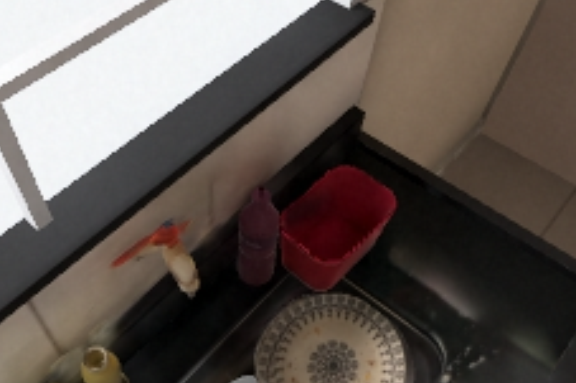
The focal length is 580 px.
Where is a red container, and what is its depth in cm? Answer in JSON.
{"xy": [348, 232], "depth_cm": 106.1}
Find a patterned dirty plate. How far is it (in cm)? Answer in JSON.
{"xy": [323, 351], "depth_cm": 101.9}
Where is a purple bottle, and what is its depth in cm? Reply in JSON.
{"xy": [257, 232], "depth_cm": 86.2}
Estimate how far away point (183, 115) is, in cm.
74.1
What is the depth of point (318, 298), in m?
1.042
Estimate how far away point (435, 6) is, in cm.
117.7
